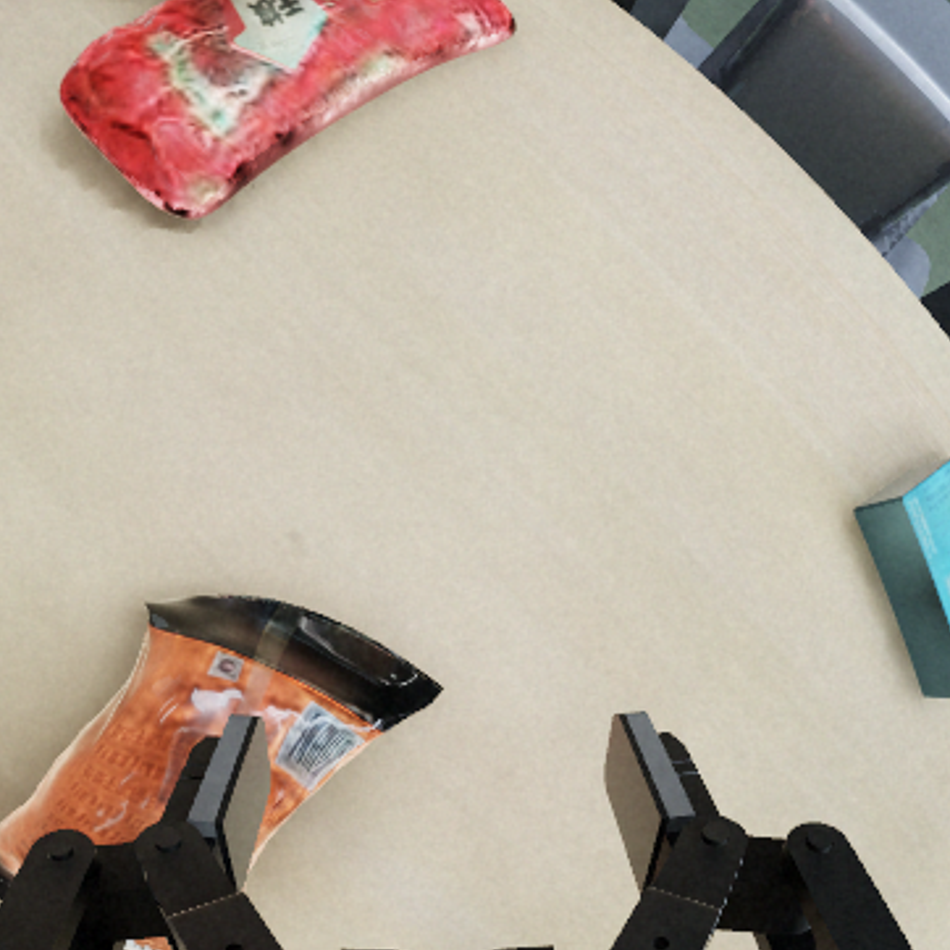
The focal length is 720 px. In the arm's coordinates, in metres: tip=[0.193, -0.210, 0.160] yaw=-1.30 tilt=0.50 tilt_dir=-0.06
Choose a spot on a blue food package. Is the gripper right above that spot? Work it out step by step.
Blue food package: pixel (930, 547)
Where the gripper would land: (389, 699)
Gap right in the picture ≈ 0.266 m
Gap up in the picture ≈ 0.047 m
Picture right, in the arm's axes = (cos(yaw), sin(yaw)) = (cos(-1.30), sin(-1.30)) = (0.267, -0.964)
Picture up, in the arm's axes = (-sin(yaw), cos(yaw)) = (0.964, 0.267)
Move = gap right × picture right + gap up × picture up = 0.266 × (0.267, -0.964) + 0.047 × (0.964, 0.267) = (0.116, -0.244) m
New position = tip + move = (0.193, -0.210) + (0.116, -0.244) = (0.309, -0.454) m
Length of the move = √(0.116² + (-0.244)²) = 0.270 m
Lined up (within 0.02 m)? 0.270 ≥ 0.02, so no
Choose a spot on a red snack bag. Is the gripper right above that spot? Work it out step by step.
Red snack bag: pixel (245, 66)
Where the gripper would land: (389, 699)
Gap right in the picture ≈ -0.067 m
Gap up in the picture ≈ 0.258 m
Picture right, in the arm's axes = (cos(yaw), sin(yaw)) = (cos(-1.30), sin(-1.30)) = (0.267, -0.964)
Picture up, in the arm's axes = (-sin(yaw), cos(yaw)) = (0.964, 0.267)
Move = gap right × picture right + gap up × picture up = -0.067 × (0.267, -0.964) + 0.258 × (0.964, 0.267) = (0.231, 0.133) m
New position = tip + move = (0.193, -0.210) + (0.231, 0.133) = (0.424, -0.077) m
Length of the move = √(0.231² + 0.133²) = 0.267 m
Lined up (within 0.02 m)? 0.267 ≥ 0.02, so no
